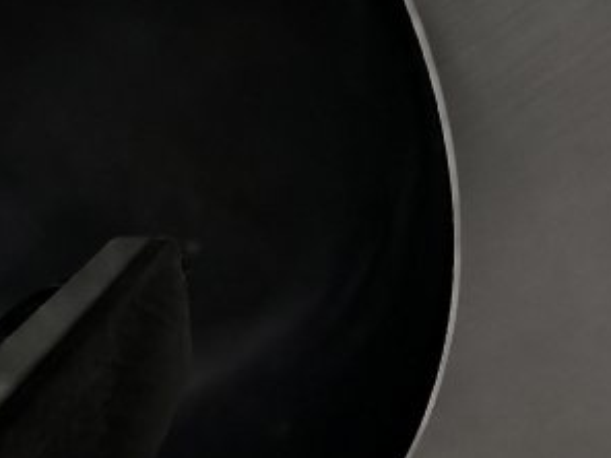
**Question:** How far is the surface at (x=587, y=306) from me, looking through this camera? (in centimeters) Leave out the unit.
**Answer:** 21.8

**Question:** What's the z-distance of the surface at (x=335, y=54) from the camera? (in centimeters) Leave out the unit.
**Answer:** 19.2

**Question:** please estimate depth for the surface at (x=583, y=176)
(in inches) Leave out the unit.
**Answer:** 7.8

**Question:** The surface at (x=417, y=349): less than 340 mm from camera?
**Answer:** yep

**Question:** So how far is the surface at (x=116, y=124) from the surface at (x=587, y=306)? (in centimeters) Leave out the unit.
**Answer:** 19.1

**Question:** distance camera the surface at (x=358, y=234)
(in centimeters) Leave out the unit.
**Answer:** 21.5

